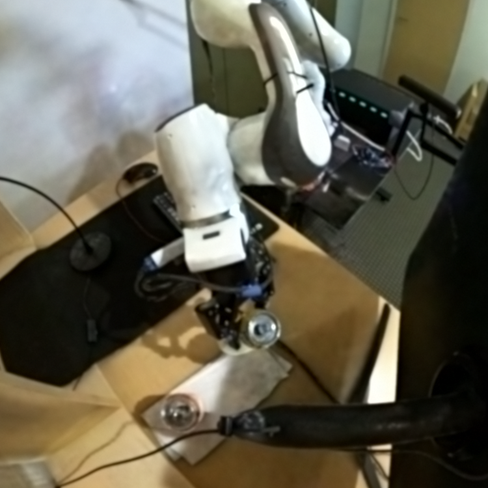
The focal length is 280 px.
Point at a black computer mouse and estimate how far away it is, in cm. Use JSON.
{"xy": [134, 172], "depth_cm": 84.7}
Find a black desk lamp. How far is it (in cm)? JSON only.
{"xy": [86, 256], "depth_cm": 68.0}
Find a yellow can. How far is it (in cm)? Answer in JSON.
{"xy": [258, 325], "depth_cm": 39.9}
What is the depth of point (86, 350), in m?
0.54
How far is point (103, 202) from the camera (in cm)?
82.8
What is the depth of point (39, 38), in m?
0.67
